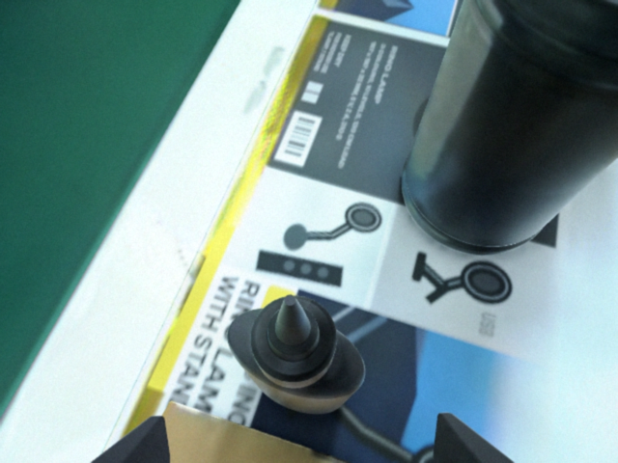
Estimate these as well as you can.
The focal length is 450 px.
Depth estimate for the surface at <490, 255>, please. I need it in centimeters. About 26.1 cm from the camera.
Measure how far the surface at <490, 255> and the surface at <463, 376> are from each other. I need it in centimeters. Around 7.1 cm.
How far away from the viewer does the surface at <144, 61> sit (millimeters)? I'd estimate 341 mm.
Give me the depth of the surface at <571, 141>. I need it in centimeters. Looks like 16.3 cm.
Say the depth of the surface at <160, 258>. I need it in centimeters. It's 26.4 cm away.
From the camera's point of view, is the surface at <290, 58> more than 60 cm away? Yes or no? No
